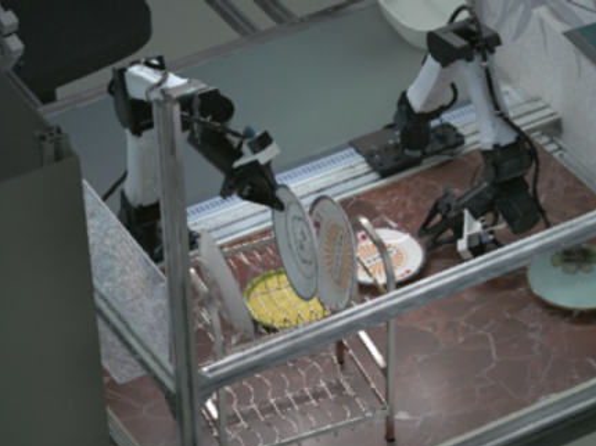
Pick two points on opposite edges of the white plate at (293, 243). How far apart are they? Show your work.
Physical size ≈ 20.1 cm
Opposite edges: (282, 183), (311, 300)
Apparent size = √((311 - 282)² + (300 - 183)²) = 121 px
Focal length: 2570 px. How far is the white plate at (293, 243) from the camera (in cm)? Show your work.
Distance from the camera = focal length · physical size / apparent size = 2570 · 20.1 / 121 = 426.9 cm
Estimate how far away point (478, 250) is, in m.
4.801
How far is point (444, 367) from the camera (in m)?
4.651
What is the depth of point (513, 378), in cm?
462.2
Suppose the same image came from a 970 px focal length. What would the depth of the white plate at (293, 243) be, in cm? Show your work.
Distance from the camera = focal length · physical size / apparent size = 970 · 20.1 / 121 = 161.1 cm
